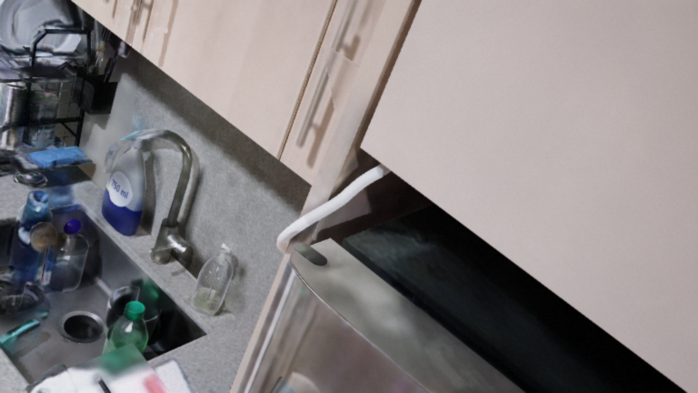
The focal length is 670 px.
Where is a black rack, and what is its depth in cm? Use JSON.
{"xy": [92, 96], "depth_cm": 173.8}
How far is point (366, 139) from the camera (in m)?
0.490
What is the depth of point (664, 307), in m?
0.373
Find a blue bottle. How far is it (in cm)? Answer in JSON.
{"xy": [29, 223], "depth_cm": 161.2}
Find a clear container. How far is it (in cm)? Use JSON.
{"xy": [206, 288], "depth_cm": 156.4}
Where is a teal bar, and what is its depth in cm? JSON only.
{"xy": [32, 327], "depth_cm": 153.6}
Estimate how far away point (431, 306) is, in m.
0.463
